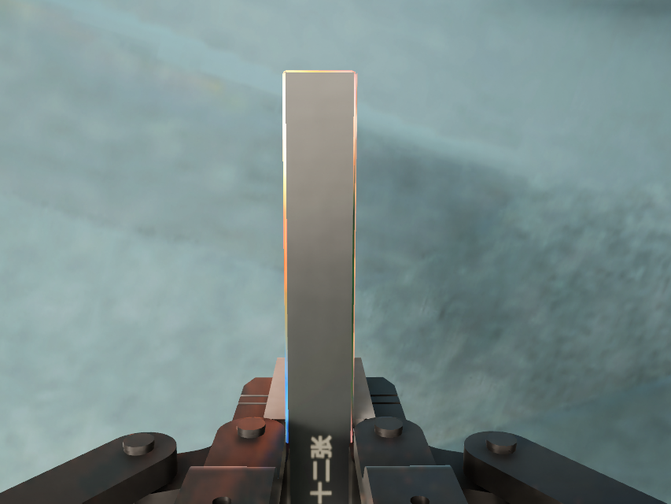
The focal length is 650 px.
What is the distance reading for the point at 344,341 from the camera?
0.382 ft

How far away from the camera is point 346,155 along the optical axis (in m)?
0.11

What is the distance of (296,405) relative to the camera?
118 millimetres

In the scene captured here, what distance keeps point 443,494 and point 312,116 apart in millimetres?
62

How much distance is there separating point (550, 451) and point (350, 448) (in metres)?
0.03

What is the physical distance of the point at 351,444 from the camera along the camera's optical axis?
0.12m

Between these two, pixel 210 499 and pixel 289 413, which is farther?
pixel 289 413

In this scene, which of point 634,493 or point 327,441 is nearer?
point 634,493

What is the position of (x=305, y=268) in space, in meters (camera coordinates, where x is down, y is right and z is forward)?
(0.003, -0.005, 0.114)

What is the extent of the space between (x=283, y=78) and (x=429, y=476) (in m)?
0.07

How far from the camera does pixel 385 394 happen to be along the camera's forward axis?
0.14m

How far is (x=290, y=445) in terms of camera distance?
12.0cm

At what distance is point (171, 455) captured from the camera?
0.345ft

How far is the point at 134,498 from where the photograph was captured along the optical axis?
9.9 cm

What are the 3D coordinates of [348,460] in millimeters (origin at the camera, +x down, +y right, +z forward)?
(38, 2, 120)

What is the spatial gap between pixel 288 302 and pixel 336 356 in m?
0.01
